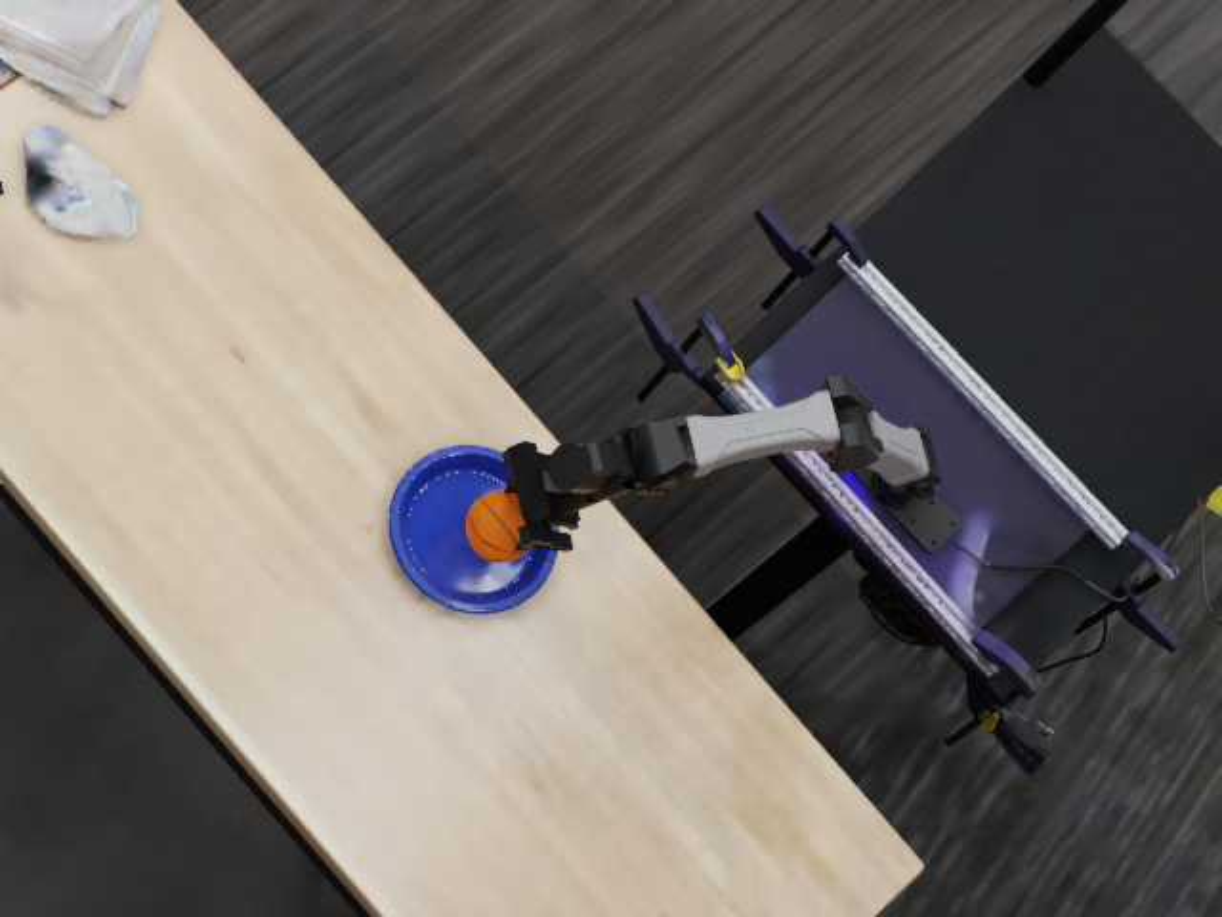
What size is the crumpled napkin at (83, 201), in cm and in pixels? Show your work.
True span ≈ 17.3 cm
Opposite edges: (23, 140), (120, 238)
Apparent span = √((120 - 23)² + (238 - 140)²) = 138 px
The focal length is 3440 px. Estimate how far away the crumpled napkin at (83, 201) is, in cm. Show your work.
Depth = focal length · true span / apparent span = 3440 · 17.3 / 138 = 431.2 cm
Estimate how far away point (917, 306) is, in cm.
468.0
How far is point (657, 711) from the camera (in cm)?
435.8
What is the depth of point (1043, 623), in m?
4.584
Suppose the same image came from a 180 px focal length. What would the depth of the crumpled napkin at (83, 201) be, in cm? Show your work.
Depth = focal length · true span / apparent span = 180 · 17.3 / 138 = 22.6 cm
